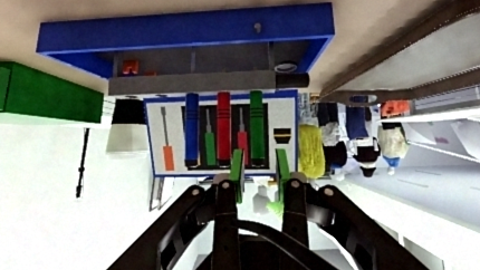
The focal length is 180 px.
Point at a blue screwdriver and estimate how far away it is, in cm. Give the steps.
Location: (193, 109)
Endpoints: (191, 93), (191, 167)
Span in the image = 167 - 93 = 74 px
True span ≈ 7.4 cm
Distance = focal length × true span / span in the image = 180 × 7.4 / 74 = 18.0 cm
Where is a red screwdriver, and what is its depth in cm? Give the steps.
Location: (221, 154)
Endpoints: (224, 91), (224, 167)
Span in the image = 167 - 91 = 76 px
True span ≈ 7.5 cm
Distance = focal length × true span / span in the image = 180 × 7.5 / 76 = 17.8 cm
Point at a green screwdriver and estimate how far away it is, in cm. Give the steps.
Location: (258, 116)
Endpoints: (255, 90), (258, 166)
Span in the image = √((258 - 255)² + (166 - 90)²) = 76 px
True span ≈ 7.4 cm
Distance = focal length × true span / span in the image = 180 × 7.4 / 76 = 17.5 cm
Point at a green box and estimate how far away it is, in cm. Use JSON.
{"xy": [3, 102], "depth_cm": 28.0}
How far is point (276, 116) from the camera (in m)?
0.362
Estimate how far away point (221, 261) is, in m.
0.075
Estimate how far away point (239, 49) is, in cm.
25.6
